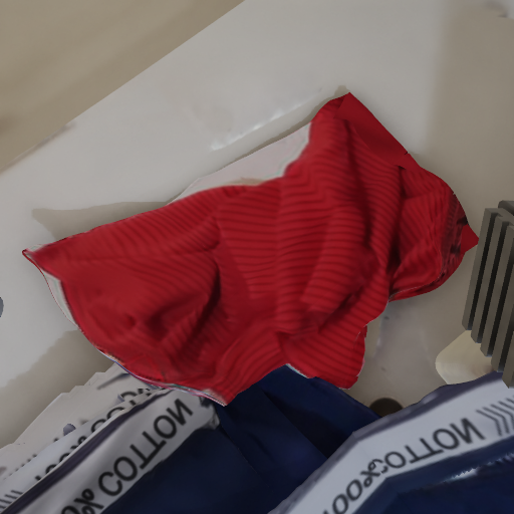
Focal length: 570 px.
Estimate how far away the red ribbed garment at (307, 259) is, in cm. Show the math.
Actual span ≈ 21.7 cm
Endpoints: (108, 357), (452, 189)
Span in pixels = sqrt((452 - 108)^2 + (357 - 189)^2) = 383 px
Depth = focal length * actual span / span in pixels = 570 * 21.7 / 383 = 32.3 cm
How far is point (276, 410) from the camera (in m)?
0.312
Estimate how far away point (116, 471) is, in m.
0.290
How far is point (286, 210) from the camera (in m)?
0.337
